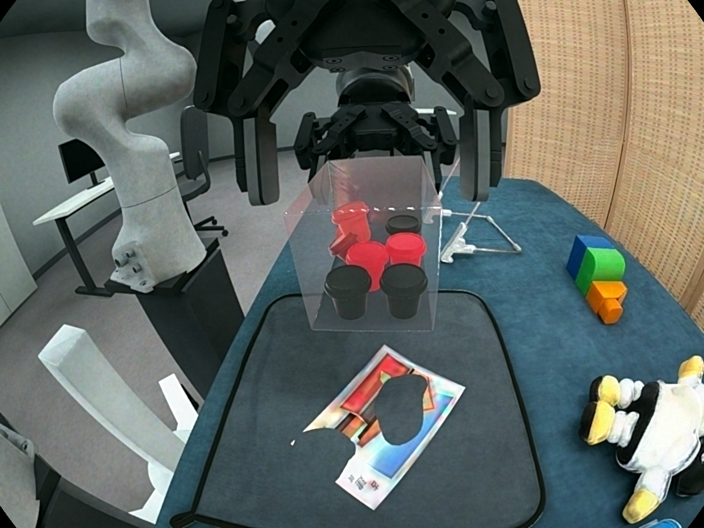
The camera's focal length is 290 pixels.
Query: Please tell me the depth of the wire stand at 454,243 as seen from the camera.
A: 42.4 cm
B: 20.2 cm
C: 9.7 cm
D: 88.8 cm
Result: A
Query: How far apart, point to point, are the green toy block at 591,268 and the picture card at 370,477?
A: 64.5 cm
B: 22.8 cm
C: 38.4 cm
D: 108.5 cm
Result: C
Query: Say how far the orange toy block at 604,303 is from the wire stand at 454,243.
A: 24.1 cm
B: 12.1 cm
C: 6.0 cm
Result: A
Query: From where the camera stands, is the clear plastic box at 389,226 or the picture card at 370,477 closer?
A: the clear plastic box
B: the picture card
Result: A
Query: Tell me how far into the scene the spot at pixel 210,42 sits, measured from the camera.
A: 1.8 cm
B: 5.3 cm
C: 3.1 cm
D: 9.3 cm
Result: D
